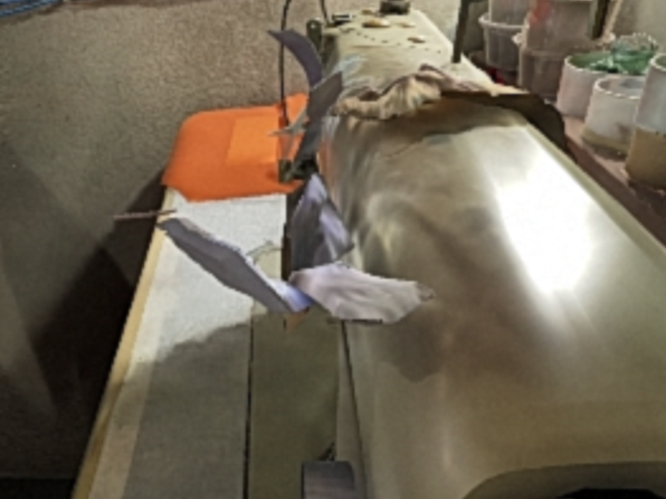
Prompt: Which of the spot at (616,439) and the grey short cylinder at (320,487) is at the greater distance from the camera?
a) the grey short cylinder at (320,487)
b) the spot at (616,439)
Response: a) the grey short cylinder at (320,487)

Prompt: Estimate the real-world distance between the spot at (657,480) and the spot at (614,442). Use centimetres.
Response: 1.1cm

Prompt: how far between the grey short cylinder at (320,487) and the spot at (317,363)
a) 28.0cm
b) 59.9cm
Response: a) 28.0cm

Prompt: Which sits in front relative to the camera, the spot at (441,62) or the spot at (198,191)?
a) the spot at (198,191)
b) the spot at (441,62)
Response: b) the spot at (441,62)

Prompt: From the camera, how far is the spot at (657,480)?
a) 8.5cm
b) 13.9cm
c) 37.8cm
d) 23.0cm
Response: b) 13.9cm

